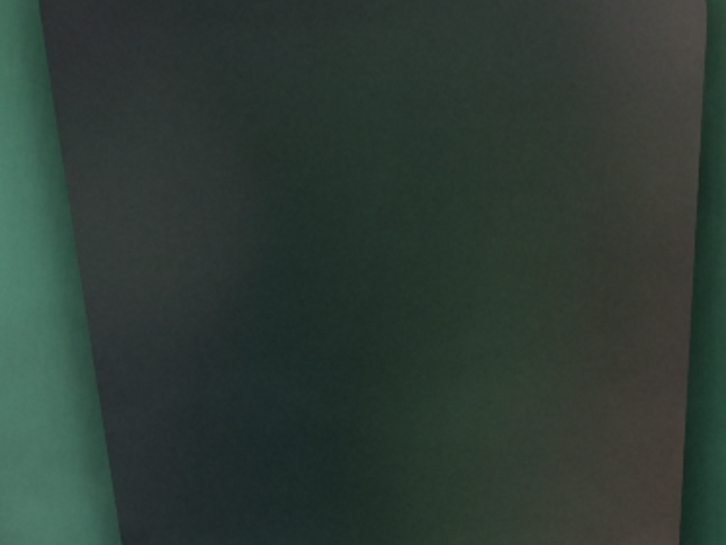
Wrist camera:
(1) The small rectangular block at (458, 384) is how far from the camera? Report lengths in meters. Use a full sentence.
Solution: The picture puts the small rectangular block at (458, 384) at a depth of 0.079 m.
(2) distance camera the spot at pixel (399, 530)
Report lengths in meters. Use a full sentence.
Solution: The estimated depth of the spot at pixel (399, 530) from the camera is 0.084 m.
(3) Work out how far the spot at pixel (621, 538) is from the camera's viewpoint. Report lengths in meters. Use a full sentence.
Solution: Along the camera's viewing axis, the spot at pixel (621, 538) is 0.084 m out.
(4) Depth estimate for the spot at pixel (361, 374), please. Report lengths in meters. Use a full sentence.
Solution: From the viewpoint of this photo, the spot at pixel (361, 374) is 0.079 m away.
(5) Can you tell how far the spot at pixel (359, 384) is from the camera? Report lengths in meters. Use a full sentence.
Solution: The spot at pixel (359, 384) sits 0.079 m from the camera.
(6) How far into the scene is the spot at pixel (427, 433), counting from the camera? Report lengths in meters. Use a full sentence.
Solution: Seen from the camera, the spot at pixel (427, 433) lies at a depth of 0.080 m.
